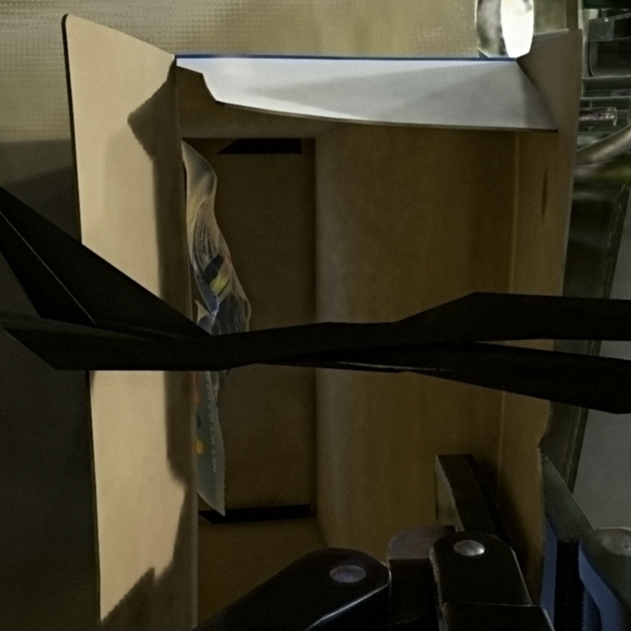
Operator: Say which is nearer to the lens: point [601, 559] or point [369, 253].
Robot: point [601, 559]
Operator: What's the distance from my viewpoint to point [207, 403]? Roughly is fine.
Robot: 11 inches
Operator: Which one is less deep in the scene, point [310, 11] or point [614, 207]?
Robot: point [310, 11]
